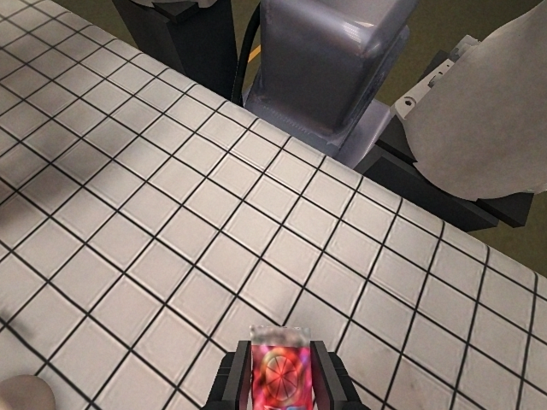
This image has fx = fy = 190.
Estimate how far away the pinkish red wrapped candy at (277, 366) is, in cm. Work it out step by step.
True size ~ 3.2 cm
Endpoints: (252, 367), (310, 366)
Apparent size = sqrt((310 - 252)**2 + (367 - 366)**2) = 58 px
Depth = focal length * true size / apparent size = 190 * 3.2 / 58 = 10.5 cm
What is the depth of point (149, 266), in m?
0.173
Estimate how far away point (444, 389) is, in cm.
15.5
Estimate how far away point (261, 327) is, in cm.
11.2
